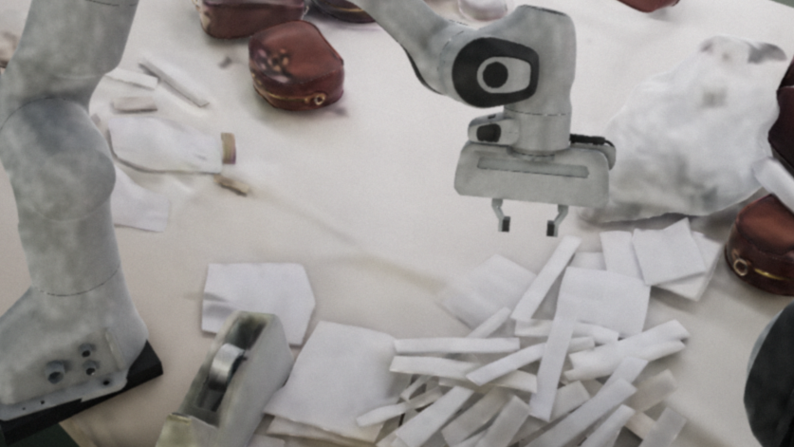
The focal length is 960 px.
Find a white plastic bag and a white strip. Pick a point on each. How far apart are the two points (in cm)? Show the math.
White plastic bag: pixel (718, 101), depth ≈ 159.0 cm
White strip: pixel (559, 353), depth ≈ 122.9 cm
Difference in the image plane ≈ 45.2 cm
Depth difference = 159.0 - 122.9 = 36.1 cm
Total distance = √(difference in the image plane² + depth difference²) = √(45.2² + 36.1²) = 57.8 cm
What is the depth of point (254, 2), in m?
2.074
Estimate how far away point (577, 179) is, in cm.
123.1
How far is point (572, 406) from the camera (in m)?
1.167
